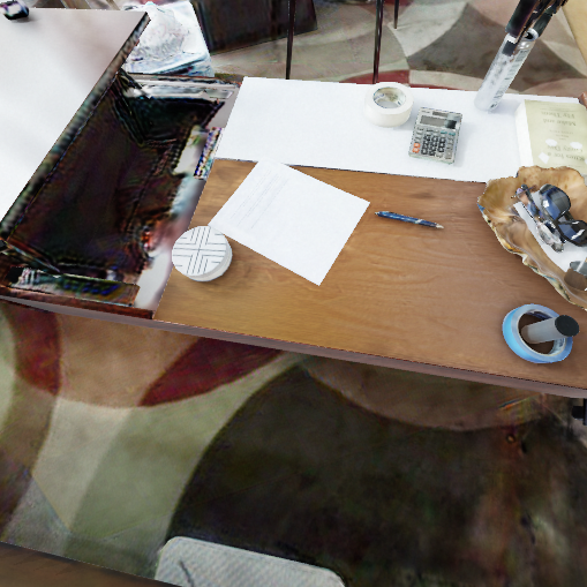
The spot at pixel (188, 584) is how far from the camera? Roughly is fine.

76 cm

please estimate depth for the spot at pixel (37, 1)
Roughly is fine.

88 cm

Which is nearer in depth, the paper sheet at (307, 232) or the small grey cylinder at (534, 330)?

the small grey cylinder

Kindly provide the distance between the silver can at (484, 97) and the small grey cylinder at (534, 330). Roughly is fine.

55 cm

